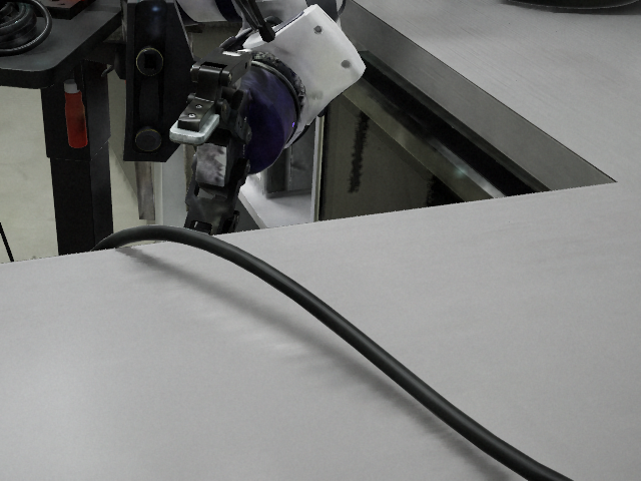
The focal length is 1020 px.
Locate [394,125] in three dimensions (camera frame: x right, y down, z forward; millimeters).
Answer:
(79, -123, 1097)

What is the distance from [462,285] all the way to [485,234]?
63 millimetres

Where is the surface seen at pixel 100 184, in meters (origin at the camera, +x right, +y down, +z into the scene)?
(-0.288, -0.073, 1.340)

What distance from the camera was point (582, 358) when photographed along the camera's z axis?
490 millimetres

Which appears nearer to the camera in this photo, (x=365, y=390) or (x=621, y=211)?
(x=365, y=390)

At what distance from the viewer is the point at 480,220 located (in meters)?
0.613

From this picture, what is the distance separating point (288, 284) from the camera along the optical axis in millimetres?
485

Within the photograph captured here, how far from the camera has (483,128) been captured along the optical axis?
32.62 inches

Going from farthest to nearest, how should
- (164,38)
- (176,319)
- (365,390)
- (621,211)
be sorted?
(164,38)
(621,211)
(176,319)
(365,390)

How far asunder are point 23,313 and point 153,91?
0.316 m

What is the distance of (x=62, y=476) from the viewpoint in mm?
398

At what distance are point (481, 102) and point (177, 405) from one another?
0.467m

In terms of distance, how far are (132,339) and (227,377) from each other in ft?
0.178

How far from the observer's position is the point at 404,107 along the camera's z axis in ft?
3.621

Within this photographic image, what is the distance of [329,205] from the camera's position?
1.319 m

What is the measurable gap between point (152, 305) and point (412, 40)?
49.8cm

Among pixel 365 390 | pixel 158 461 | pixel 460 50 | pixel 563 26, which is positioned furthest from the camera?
pixel 563 26

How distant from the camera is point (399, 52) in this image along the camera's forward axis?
0.955m

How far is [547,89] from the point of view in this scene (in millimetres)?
830

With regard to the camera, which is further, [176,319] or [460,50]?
[460,50]

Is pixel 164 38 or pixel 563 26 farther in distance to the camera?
pixel 563 26

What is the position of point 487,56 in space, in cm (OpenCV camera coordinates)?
(14.7, -16.2, 89.9)

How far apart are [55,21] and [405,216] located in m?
0.601
